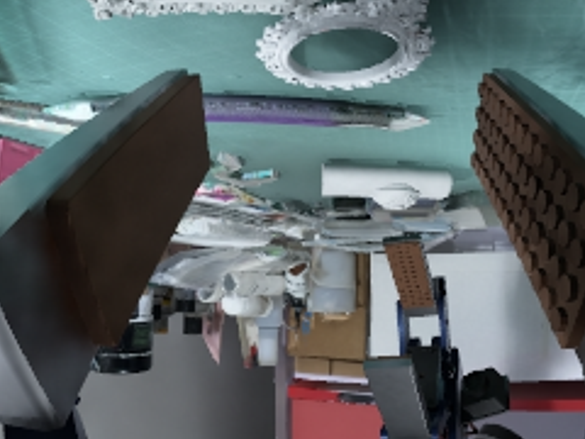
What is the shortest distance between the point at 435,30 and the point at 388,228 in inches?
12.35

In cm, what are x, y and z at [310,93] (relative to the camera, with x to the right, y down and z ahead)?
(0.6, -4.1, 16.0)

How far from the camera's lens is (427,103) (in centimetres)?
16.3

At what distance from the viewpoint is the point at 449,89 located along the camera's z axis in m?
0.148

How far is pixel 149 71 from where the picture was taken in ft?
0.465

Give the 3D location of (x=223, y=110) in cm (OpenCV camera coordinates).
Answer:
(-2.2, -3.5, 15.6)

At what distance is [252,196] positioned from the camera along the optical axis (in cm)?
34.3

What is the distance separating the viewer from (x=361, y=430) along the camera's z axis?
1.929 feet

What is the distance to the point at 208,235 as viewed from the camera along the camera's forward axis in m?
0.326

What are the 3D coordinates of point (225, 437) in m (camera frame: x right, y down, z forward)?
(-0.127, 0.390, 0.837)

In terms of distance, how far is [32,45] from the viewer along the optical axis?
0.387 feet

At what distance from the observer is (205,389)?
0.796 m

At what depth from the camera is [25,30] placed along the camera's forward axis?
110 millimetres

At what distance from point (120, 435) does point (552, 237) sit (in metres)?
0.664
